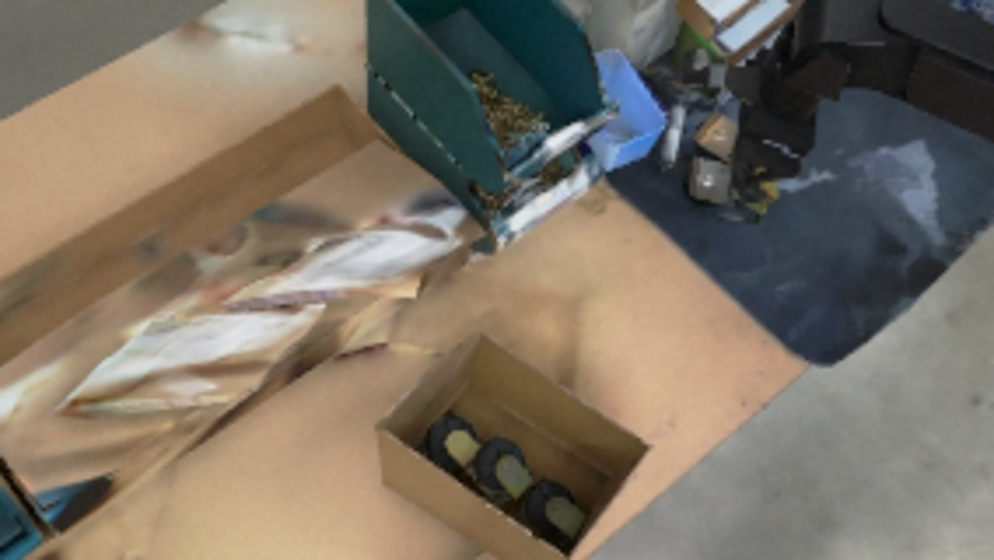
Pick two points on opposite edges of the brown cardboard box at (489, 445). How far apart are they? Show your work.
True span ≈ 21.6 cm
Endpoints: (406, 389), (599, 521)
Span in pixels = √((599 - 406)² + (521 - 389)²) = 234 px
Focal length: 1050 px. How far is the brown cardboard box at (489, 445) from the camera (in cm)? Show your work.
Distance = focal length · true span / span in pixels = 1050 · 21.6 / 234 = 96.9 cm
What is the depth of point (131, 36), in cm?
236.6
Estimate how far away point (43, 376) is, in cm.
92.2
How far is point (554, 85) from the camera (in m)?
1.021
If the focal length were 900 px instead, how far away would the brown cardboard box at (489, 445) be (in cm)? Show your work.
Distance = focal length · true span / span in pixels = 900 · 21.6 / 234 = 83.1 cm
